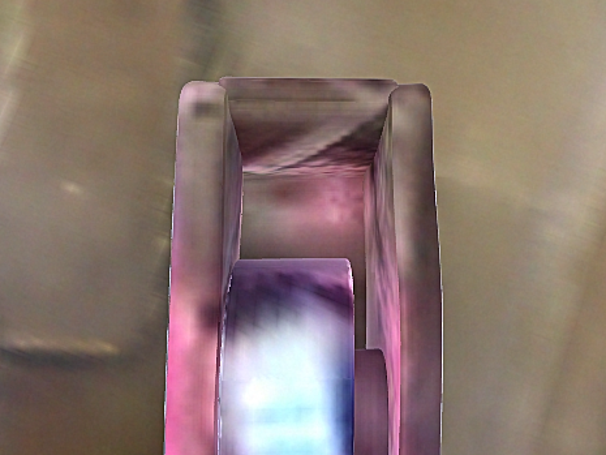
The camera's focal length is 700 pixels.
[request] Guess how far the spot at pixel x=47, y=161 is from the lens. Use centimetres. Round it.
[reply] about 20 centimetres
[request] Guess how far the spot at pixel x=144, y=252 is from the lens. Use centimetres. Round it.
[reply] about 20 centimetres
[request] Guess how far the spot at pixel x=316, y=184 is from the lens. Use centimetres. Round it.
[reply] about 18 centimetres
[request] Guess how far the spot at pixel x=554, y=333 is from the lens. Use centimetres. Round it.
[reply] about 20 centimetres
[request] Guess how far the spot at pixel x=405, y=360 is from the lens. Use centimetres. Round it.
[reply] about 12 centimetres
